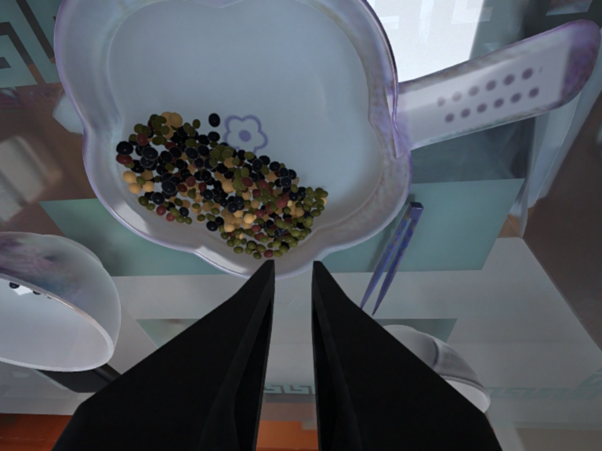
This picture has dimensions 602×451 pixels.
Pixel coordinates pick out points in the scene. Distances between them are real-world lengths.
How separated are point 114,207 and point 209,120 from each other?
0.213ft

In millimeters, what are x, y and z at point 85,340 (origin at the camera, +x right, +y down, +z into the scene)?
(-168, 90, 230)

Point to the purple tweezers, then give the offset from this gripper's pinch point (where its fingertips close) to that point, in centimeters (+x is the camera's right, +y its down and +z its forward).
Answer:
(415, 214), offset (6.9, -2.5, 5.5)

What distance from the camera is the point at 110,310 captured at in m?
0.190

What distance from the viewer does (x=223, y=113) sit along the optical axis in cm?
14.3

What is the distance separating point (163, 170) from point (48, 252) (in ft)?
0.288

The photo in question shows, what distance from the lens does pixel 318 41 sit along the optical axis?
0.121 meters

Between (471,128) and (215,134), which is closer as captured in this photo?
(471,128)

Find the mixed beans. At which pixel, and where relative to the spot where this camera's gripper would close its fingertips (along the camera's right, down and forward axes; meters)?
(201, 159), offset (-0.044, -0.049, 0.022)

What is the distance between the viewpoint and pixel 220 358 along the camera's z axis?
53 mm

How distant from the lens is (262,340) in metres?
0.097

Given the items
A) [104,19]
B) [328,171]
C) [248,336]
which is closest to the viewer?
[248,336]

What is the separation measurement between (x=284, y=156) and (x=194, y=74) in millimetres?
55

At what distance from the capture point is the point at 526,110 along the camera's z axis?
111 millimetres

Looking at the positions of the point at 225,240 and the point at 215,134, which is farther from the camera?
the point at 225,240

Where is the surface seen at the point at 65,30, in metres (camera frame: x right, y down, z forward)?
(-0.078, -0.064, 0.097)

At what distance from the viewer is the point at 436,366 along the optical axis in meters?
0.201

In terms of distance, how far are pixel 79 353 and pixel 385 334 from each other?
25.8 centimetres

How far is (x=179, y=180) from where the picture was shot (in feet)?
0.501
